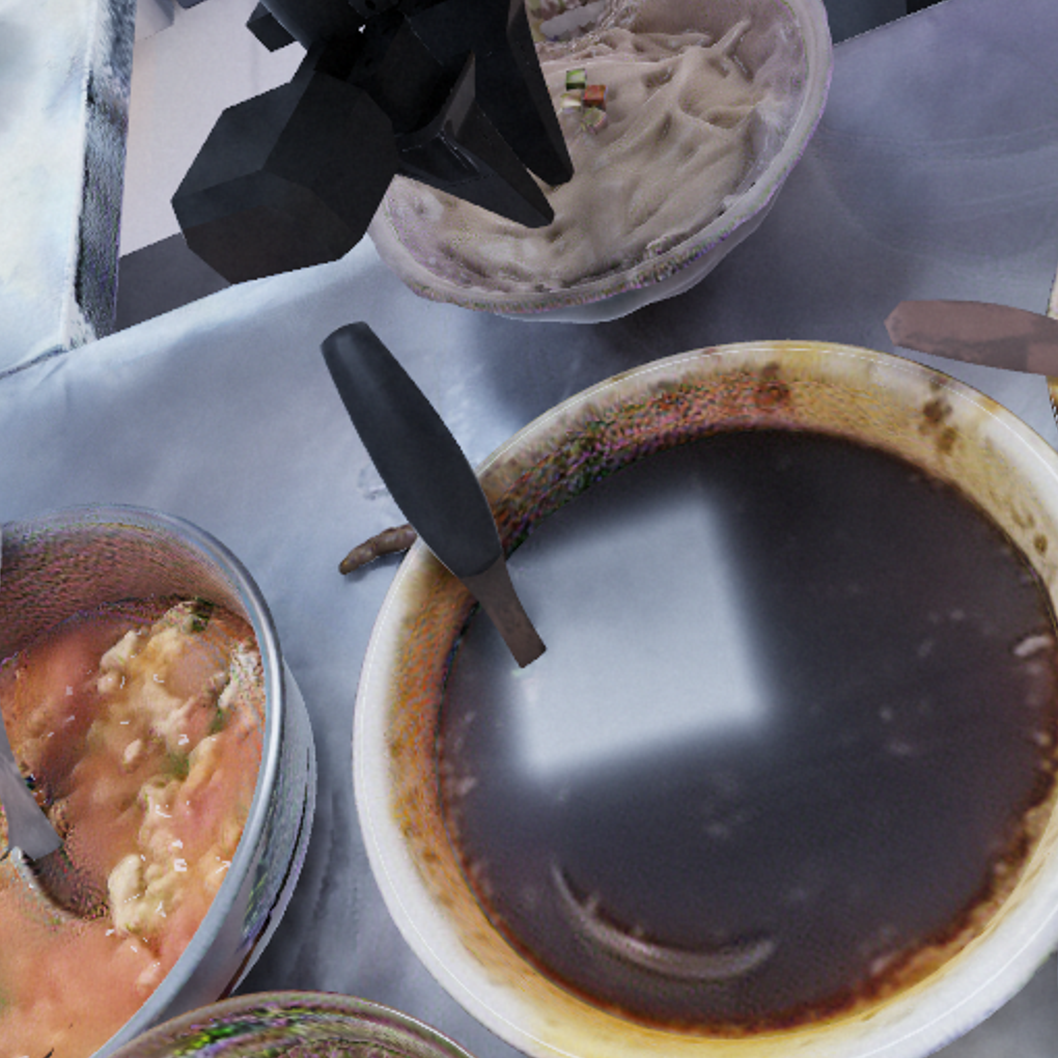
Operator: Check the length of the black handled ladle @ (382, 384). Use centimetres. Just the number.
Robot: 13
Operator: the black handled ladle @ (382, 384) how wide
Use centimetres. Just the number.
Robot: 3
